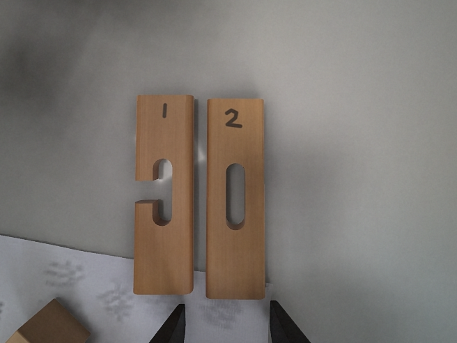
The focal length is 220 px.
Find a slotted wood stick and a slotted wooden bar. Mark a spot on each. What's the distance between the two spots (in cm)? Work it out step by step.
Slotted wood stick: pixel (168, 273), depth ~ 9.9 cm
Slotted wooden bar: pixel (241, 277), depth ~ 9.8 cm
Difference in the image plane ~ 3.3 cm
Depth difference = 9.9 - 9.8 = 0.1 cm
Distance = sqrt(difference in the image plane**2 + depth difference**2) = sqrt(3.3**2 + 0.1**2) = 3.3 cm
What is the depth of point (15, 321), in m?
0.106
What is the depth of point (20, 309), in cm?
10.6
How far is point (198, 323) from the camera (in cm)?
10.6
